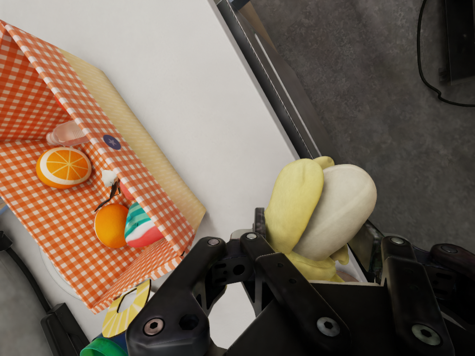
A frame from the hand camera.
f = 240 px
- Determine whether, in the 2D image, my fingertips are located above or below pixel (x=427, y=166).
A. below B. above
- A
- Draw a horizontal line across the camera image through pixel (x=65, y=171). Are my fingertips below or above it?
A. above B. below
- B
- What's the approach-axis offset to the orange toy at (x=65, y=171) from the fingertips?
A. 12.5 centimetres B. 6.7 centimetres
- A
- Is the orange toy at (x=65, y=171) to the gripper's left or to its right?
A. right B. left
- B
